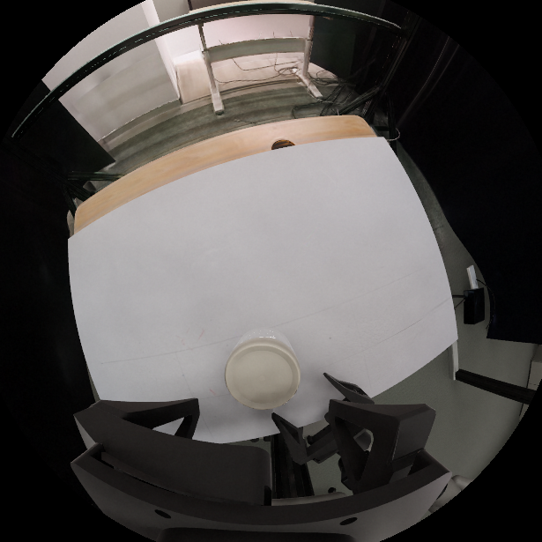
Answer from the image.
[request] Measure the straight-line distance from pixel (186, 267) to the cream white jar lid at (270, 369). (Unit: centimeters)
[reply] about 21.1 centimetres
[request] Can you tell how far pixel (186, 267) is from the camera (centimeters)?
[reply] about 31.1 centimetres
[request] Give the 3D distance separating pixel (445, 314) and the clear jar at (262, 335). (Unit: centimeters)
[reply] about 38.4 centimetres
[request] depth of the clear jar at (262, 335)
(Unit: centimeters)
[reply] about 22.3 centimetres
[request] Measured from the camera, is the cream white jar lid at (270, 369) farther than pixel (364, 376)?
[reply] no
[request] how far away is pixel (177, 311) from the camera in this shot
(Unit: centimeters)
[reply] about 30.2 centimetres
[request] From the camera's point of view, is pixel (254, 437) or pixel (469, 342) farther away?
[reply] pixel (469, 342)
